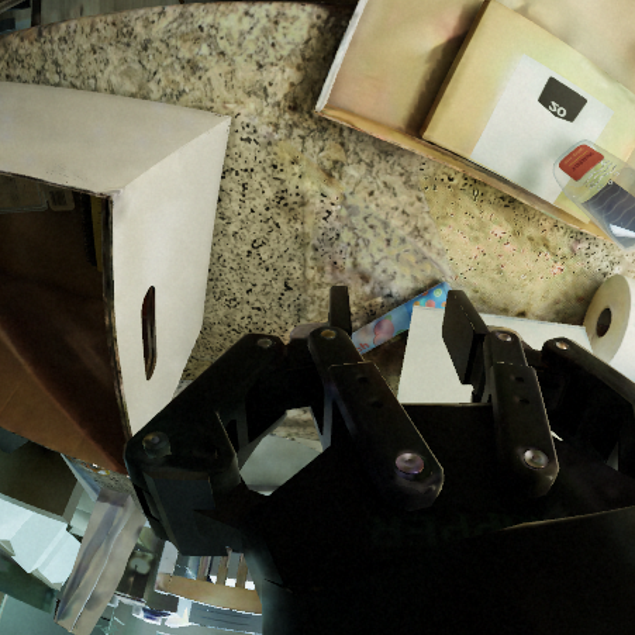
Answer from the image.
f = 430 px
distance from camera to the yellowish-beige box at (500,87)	0.352 meters
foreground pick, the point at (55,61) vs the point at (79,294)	the point at (55,61)
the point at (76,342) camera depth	0.513 meters
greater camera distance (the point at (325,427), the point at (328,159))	the point at (328,159)
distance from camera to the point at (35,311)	0.530 meters
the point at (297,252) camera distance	0.518 meters
